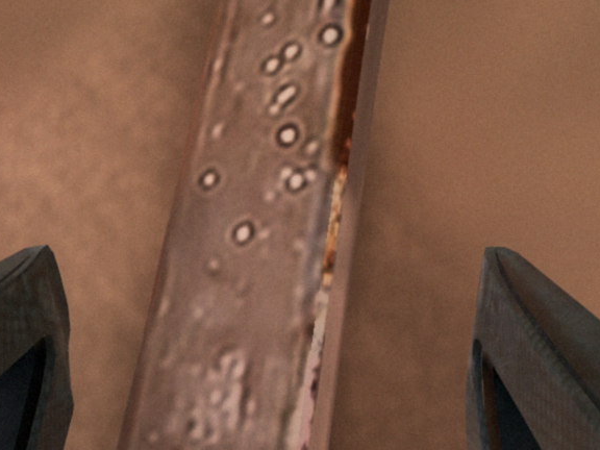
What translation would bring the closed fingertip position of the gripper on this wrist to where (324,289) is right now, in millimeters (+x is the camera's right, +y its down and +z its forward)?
(9, 4, 48)

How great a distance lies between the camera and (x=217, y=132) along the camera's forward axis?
16.5cm

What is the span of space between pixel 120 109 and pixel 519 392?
0.147 m

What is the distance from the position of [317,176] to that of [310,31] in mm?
31

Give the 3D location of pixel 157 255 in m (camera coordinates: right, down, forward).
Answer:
(-0.033, 0.007, 0.191)

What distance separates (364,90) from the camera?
0.167m

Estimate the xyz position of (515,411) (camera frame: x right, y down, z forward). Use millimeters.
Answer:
(26, 22, 95)

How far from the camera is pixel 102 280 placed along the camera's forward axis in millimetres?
193

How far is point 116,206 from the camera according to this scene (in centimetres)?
19.6

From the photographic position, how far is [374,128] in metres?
0.184

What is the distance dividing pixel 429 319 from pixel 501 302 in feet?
0.285

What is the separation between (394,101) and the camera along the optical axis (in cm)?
18.4

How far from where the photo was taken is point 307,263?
154 millimetres

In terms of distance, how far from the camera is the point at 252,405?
15.0cm

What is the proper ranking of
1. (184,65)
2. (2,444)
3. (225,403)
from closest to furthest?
1. (2,444)
2. (225,403)
3. (184,65)

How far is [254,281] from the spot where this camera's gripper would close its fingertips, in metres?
0.049

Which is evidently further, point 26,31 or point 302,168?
point 26,31

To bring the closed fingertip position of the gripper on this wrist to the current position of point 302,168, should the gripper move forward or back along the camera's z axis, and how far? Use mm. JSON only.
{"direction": "forward", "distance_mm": 52}

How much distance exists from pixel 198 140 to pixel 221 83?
1.3cm

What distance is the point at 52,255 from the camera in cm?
10.6

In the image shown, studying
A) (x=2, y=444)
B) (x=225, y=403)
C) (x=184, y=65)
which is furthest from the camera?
(x=184, y=65)

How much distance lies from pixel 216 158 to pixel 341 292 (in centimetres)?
3.7

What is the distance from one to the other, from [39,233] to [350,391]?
0.086 metres

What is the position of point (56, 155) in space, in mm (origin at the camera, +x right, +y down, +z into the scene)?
(-60, -17, 203)

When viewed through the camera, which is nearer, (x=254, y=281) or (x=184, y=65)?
(x=254, y=281)

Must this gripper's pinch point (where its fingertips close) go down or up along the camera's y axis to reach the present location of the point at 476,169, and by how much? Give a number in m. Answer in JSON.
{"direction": "up", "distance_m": 0.021}

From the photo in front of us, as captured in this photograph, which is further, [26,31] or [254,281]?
[26,31]
